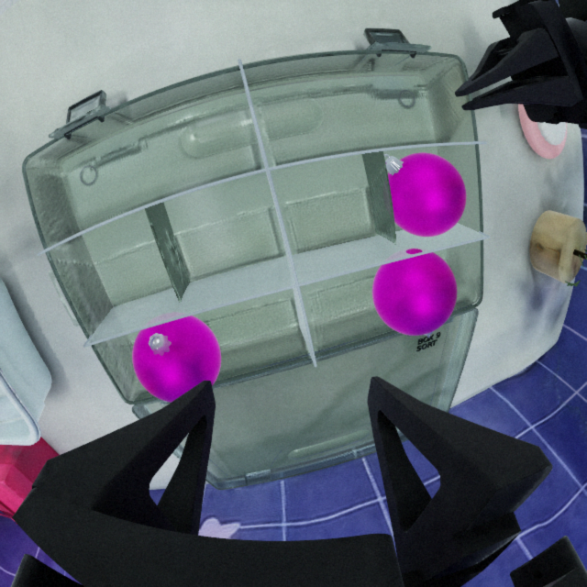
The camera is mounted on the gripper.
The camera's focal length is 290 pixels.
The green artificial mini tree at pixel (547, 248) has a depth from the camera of 223 millimetres.
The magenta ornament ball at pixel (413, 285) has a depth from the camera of 156 millimetres.
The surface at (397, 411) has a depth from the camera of 83 millimetres.
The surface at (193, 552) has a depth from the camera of 30 millimetres.
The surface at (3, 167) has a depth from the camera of 134 millimetres.
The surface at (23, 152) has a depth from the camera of 136 millimetres.
